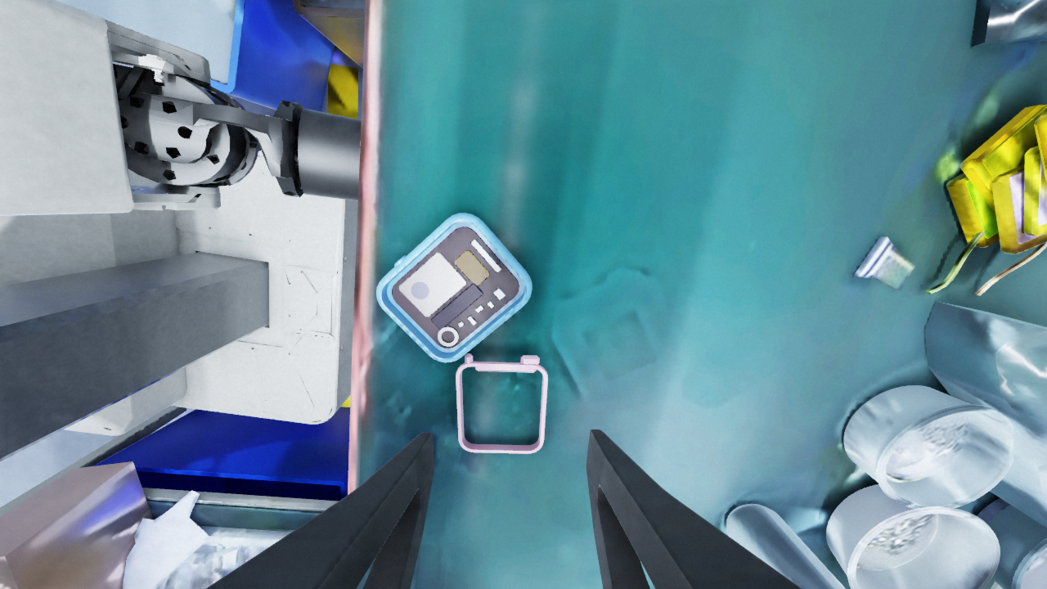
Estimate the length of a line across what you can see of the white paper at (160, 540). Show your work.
Real size ≈ 9.9 cm
Opposite edges: (141, 520), (181, 562)
Apparent size = √((181 - 141)² + (562 - 520)²) = 58 px
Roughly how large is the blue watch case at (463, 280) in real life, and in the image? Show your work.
Real size ≈ 4.6 cm
Opposite edges: (404, 331), (504, 246)
Apparent size = √((504 - 404)² + (331 - 246)²) = 131 px
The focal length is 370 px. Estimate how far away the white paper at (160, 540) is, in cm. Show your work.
Distance = focal length · real size / apparent size = 370 · 9.9 / 58 = 63.2 cm
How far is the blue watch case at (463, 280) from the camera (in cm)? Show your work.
Distance = focal length · real size / apparent size = 370 · 4.6 / 131 = 13.0 cm
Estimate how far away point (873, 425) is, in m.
0.141
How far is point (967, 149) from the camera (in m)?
0.125
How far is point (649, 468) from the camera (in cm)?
15.6
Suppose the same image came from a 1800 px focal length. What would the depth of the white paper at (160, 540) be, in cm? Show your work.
Distance = focal length · real size / apparent size = 1800 · 9.9 / 58 = 307.2 cm
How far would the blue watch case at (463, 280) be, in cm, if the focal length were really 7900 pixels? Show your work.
Distance = focal length · real size / apparent size = 7900 · 4.6 / 131 = 277.4 cm
